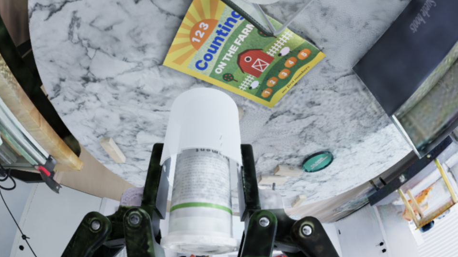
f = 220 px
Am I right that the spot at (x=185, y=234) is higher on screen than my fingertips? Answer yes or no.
no

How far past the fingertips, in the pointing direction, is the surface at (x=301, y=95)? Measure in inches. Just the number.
7.7

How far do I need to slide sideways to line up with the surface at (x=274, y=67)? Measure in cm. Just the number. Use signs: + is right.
9.4

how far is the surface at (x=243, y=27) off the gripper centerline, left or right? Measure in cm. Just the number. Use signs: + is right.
4.3

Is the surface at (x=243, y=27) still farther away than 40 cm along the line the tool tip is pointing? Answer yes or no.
no

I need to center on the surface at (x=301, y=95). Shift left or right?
right

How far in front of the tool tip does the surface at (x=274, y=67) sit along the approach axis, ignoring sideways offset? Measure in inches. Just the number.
7.2

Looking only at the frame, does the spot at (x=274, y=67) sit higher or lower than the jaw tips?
higher

